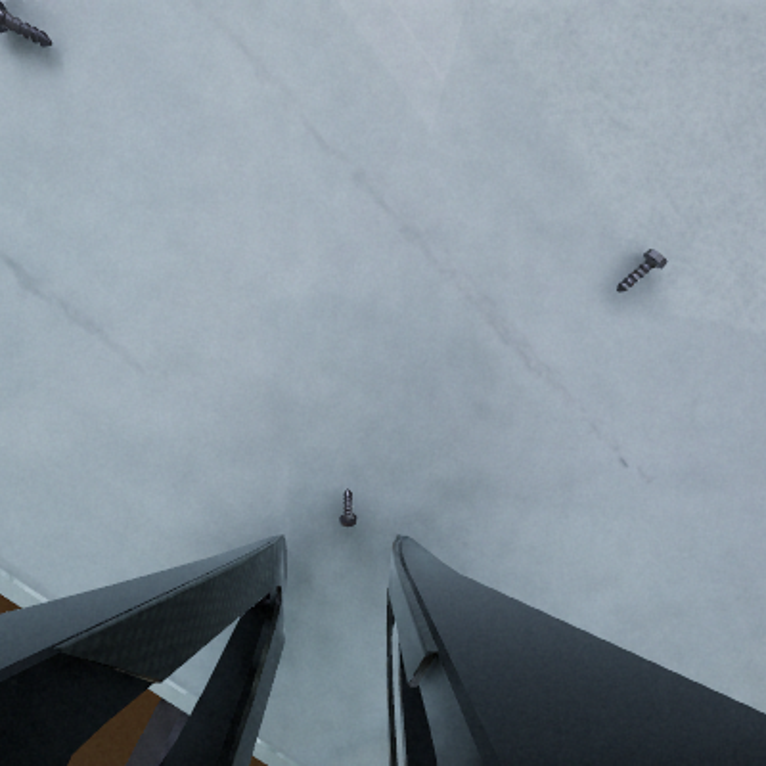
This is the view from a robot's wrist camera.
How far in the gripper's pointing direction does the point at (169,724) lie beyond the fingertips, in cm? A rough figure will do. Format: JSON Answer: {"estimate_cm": 11}
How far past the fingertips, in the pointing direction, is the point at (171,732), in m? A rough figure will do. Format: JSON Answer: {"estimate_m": 0.10}
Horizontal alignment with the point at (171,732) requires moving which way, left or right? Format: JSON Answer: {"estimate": "left"}
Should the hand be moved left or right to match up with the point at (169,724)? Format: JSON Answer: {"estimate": "left"}
